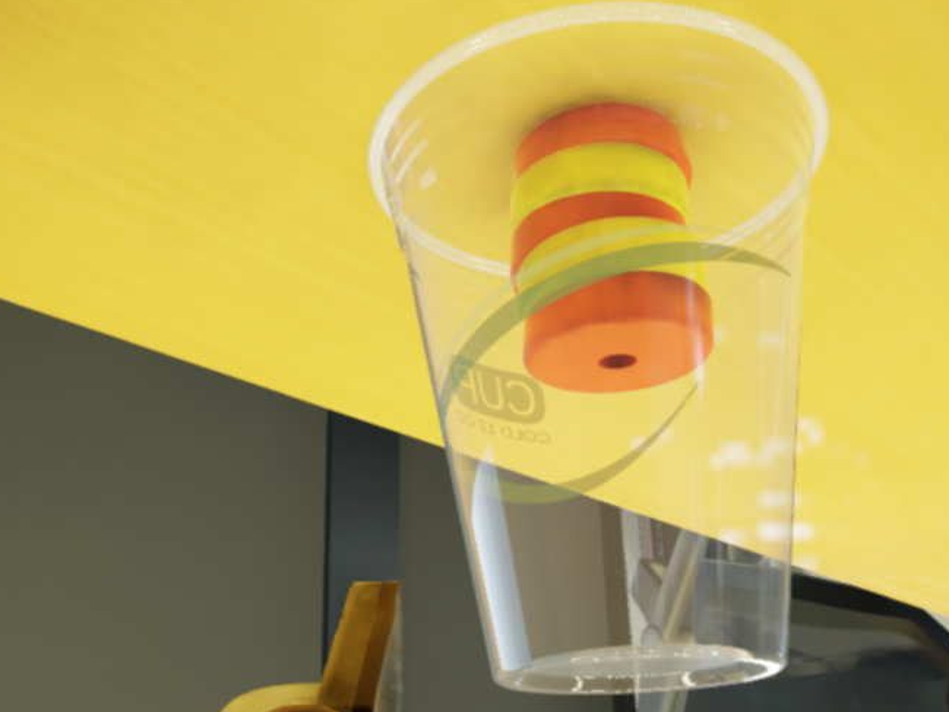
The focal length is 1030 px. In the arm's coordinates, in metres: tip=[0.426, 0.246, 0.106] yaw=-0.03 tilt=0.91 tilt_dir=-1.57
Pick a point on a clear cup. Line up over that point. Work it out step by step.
Clear cup: at (559, 383)
Spot straight below the gripper: (639, 330)
Gap right in the image ≈ -0.016 m
Gap up in the image ≈ 0.012 m (as if seen from straight overhead; perspective puts the point's pixel below the landing spot)
Image right, in the arm's axes = (cos(yaw), sin(yaw)) = (cos(-0.03), sin(-0.03)) = (1.000, -0.030)
Image up, in the arm's axes = (-sin(yaw), cos(yaw)) = (0.030, 1.000)
Move = gap right × image right + gap up × image up = -0.016 × (1.000, -0.030) + 0.012 × (0.030, 1.000) = (-0.016, 0.012) m
New position = tip + move = (0.426, 0.246) + (-0.016, 0.012) = (0.410, 0.258) m
Length of the move = √((-0.016)² + 0.012²) = 0.02000 m
Lined up to begin with (within 0.02 m)? 0.02000 ≥ 0.02, so no
